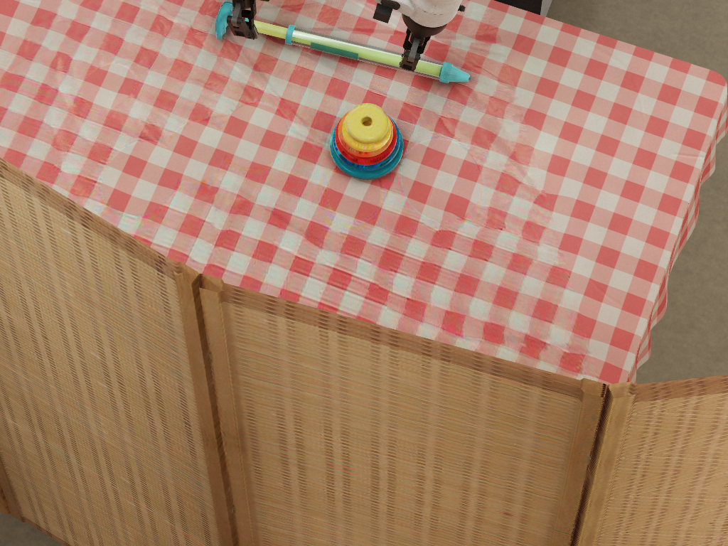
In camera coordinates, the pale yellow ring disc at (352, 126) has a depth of 14.0 feet.
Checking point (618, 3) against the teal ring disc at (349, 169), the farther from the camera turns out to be point (618, 3).
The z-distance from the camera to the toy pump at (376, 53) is 14.4 feet.
